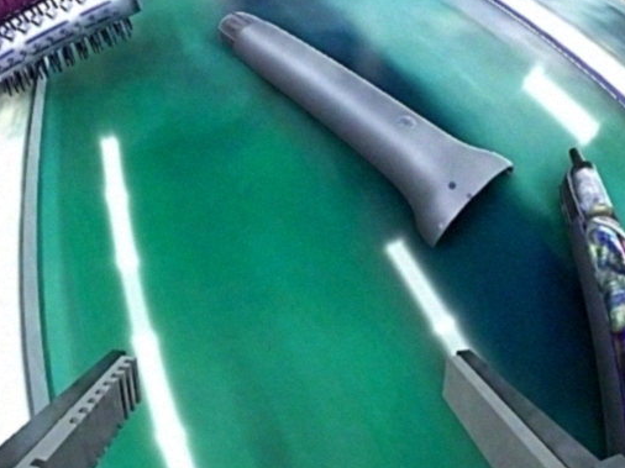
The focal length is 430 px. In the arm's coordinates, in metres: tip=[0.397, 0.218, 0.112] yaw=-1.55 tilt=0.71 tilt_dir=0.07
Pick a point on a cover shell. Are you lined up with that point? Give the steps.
Cover shell: pixel (411, 166)
Spot straight below the gripper: (300, 422)
Gap right in the picture ≈ 0.058 m
Gap up in the picture ≈ 0.118 m
Picture right, in the arm's axes = (cos(yaw), sin(yaw)) = (cos(-1.55), sin(-1.55)) = (0.021, -1.000)
Picture up, in the arm's axes = (-sin(yaw), cos(yaw)) = (1.000, 0.021)
Move = gap right · picture right + gap up · picture up = 0.058 · (0.021, -1.000) + 0.118 · (1.000, 0.021) = (0.119, -0.056) m
New position = tip + move = (0.397, 0.218) + (0.119, -0.056) = (0.516, 0.162) m
Distance to move = √(0.119² + (-0.056)²) = 0.132 m
Lined up (within 0.02 m)? 0.132 ≥ 0.02, so no
